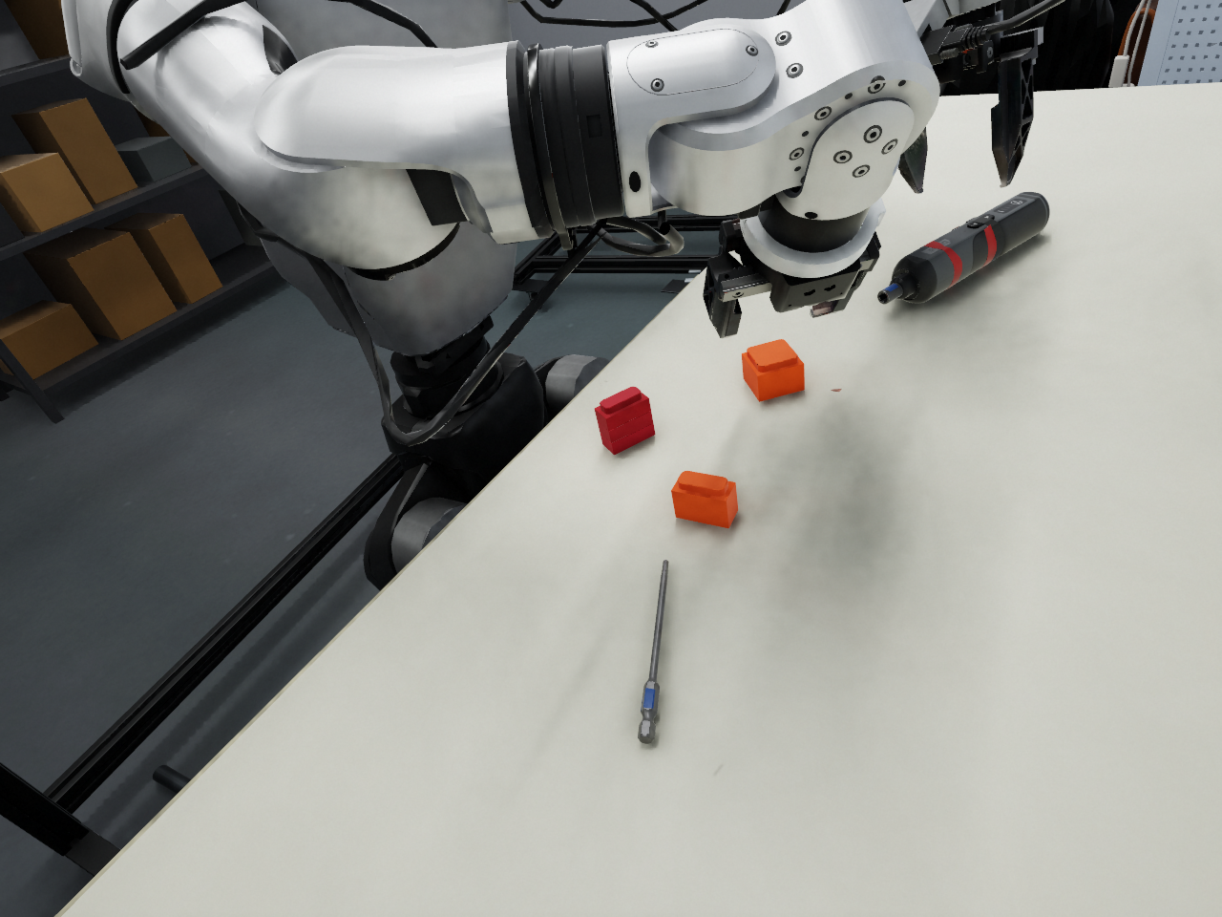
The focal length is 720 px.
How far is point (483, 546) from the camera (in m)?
0.41
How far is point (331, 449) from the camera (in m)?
1.97
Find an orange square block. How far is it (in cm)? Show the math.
Position in the image: (777, 363)
Opposite edges: (743, 377), (801, 362)
Span in pixels = sqrt((801 - 743)**2 + (377 - 362)**2) = 60 px
Physical span ~ 4.1 cm
Depth = focal length * physical span / span in pixels = 720 * 4.1 / 60 = 49.2 cm
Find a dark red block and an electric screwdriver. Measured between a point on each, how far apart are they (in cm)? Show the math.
Dark red block: pixel (626, 422), depth ~ 44.2 cm
Electric screwdriver: pixel (1017, 225), depth ~ 54.3 cm
Offset across the image ~ 33.6 cm
Depth offset = 54.3 - 44.2 = 10.1 cm
Total distance = sqrt(offset across the image**2 + depth offset**2) = sqrt(33.6**2 + 10.1**2) = 35.1 cm
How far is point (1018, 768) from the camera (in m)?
0.26
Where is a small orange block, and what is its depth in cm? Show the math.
Position in the image: (705, 500)
Opposite edges: (671, 491), (737, 505)
Span in pixels = sqrt((737 - 671)**2 + (505 - 491)**2) = 67 px
Physical span ~ 3.7 cm
Depth = focal length * physical span / span in pixels = 720 * 3.7 / 67 = 39.8 cm
